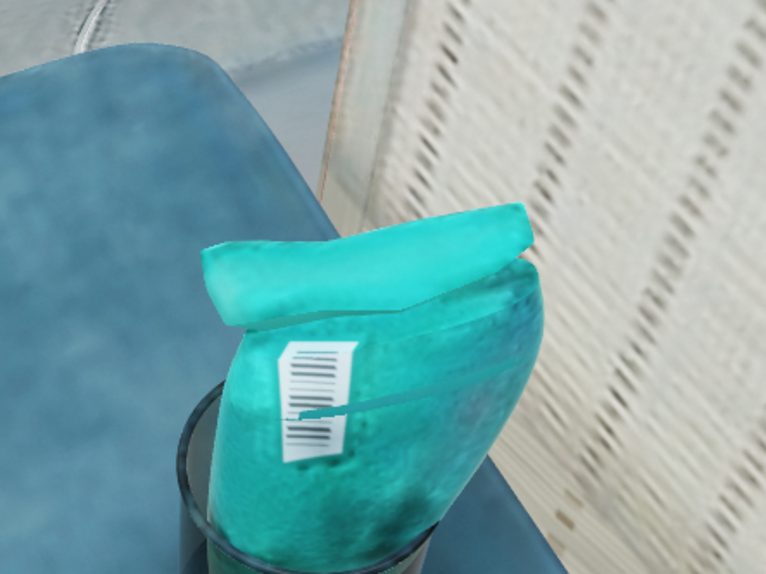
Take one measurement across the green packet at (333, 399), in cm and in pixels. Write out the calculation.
True size: about 9.5 cm
Opposite edges: (219, 415), (531, 372)
Size in pixels = sqrt((531 - 219)^2 + (415 - 372)^2) = 315 px
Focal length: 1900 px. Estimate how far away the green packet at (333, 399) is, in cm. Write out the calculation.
Depth = focal length * true size / size in pixels = 1900 * 9.5 / 315 = 57.3 cm
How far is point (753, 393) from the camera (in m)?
0.727
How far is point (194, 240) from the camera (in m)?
0.789
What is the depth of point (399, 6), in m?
0.782
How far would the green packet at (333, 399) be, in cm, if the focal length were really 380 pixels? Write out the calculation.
Depth = focal length * true size / size in pixels = 380 * 9.5 / 315 = 11.5 cm
